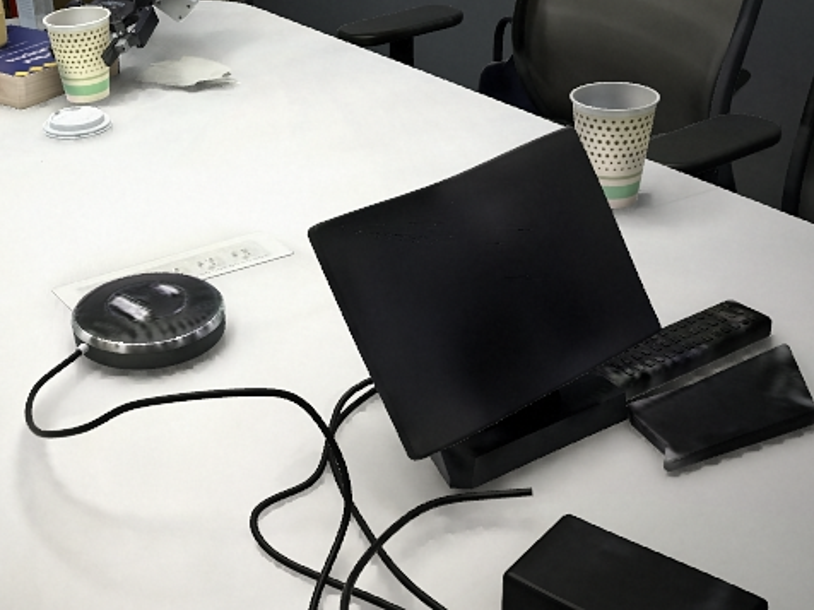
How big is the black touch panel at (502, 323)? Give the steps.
True size ≈ 22.0 cm
Edges: (441, 180), (557, 450)
Size in the image = sqrt((557 - 441)^2 + (450 - 180)^2) = 294 px
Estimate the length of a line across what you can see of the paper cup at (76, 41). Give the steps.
True size ≈ 13.4 cm
Edges: (76, 7), (76, 102)
Size in the image = 102 - 7 = 95 px
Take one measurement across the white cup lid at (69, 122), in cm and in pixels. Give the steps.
True size ≈ 8.9 cm
Edges: (42, 127), (111, 117)
Size in the image = sqrt((111 - 42)^2 + (127 - 117)^2) = 70 px
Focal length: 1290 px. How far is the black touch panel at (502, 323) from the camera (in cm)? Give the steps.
Distance from the camera = focal length * true size / size in the image = 1290 * 22.0 / 294 = 96.5 cm
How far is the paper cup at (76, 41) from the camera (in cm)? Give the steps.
Distance from the camera = focal length * true size / size in the image = 1290 * 13.4 / 95 = 182.0 cm
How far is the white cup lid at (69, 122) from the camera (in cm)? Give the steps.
Distance from the camera = focal length * true size / size in the image = 1290 * 8.9 / 70 = 164.0 cm
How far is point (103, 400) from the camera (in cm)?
107.9
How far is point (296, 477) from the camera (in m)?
0.963
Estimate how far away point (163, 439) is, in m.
1.020
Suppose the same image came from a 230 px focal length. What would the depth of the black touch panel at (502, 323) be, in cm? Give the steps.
Distance from the camera = focal length * true size / size in the image = 230 * 22.0 / 294 = 17.2 cm
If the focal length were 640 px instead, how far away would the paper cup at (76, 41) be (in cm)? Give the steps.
Distance from the camera = focal length * true size / size in the image = 640 * 13.4 / 95 = 90.3 cm
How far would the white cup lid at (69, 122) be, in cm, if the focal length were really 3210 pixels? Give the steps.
Distance from the camera = focal length * true size / size in the image = 3210 * 8.9 / 70 = 408.1 cm
